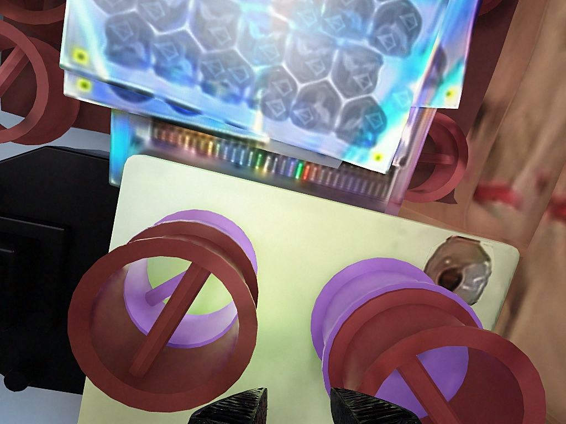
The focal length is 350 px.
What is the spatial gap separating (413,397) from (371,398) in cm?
19.9

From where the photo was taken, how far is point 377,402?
0.15 metres

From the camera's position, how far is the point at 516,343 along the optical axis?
323mm

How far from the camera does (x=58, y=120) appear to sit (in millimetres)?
409

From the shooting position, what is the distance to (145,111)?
328mm

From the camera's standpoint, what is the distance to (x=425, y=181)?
512mm

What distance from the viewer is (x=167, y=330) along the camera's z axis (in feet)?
0.76

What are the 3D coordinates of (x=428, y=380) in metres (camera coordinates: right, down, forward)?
(0.097, 0.113, 0.231)

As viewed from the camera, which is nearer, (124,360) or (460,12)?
(124,360)

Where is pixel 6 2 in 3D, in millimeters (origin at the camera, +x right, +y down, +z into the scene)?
(-273, -207, 341)

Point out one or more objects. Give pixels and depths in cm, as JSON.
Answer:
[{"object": "red plastic reel", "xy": [502, 380], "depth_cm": 24.3}]

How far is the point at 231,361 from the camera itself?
22.6 centimetres

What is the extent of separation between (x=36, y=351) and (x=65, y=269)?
0.723 ft

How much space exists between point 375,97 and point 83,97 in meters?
0.27

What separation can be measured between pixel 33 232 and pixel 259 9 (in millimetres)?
714

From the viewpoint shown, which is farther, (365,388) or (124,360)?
(124,360)

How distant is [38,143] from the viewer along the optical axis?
42.1 centimetres

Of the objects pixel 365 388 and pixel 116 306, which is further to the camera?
pixel 116 306
